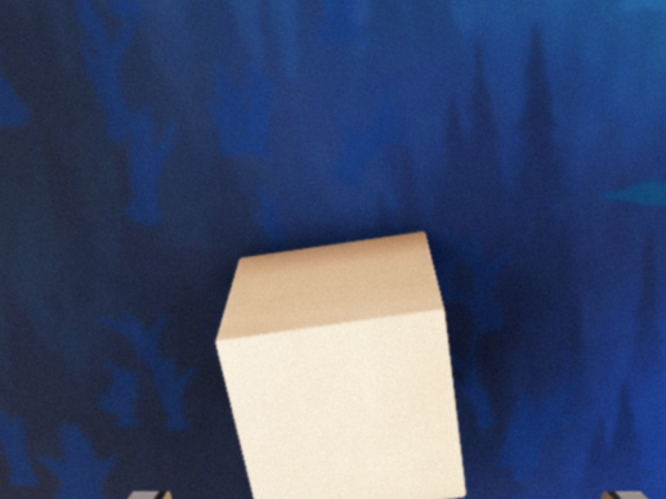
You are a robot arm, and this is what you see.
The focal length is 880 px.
Between point (114, 185) and the large wooden block located at (353, 395), the one lying at greater depth is point (114, 185).
Between point (215, 43) and the large wooden block located at (353, 395), the distance is 109 millimetres.
Measured in 3D, the distance from point (604, 333) to point (232, 183) is 132 millimetres.
From the look of it, point (604, 333) is 291 millimetres from the camera.
The real-world distance between point (114, 185) and point (334, 461) is approximately 108 millimetres.
As for point (475, 364) and point (334, 461), the farther away is point (475, 364).
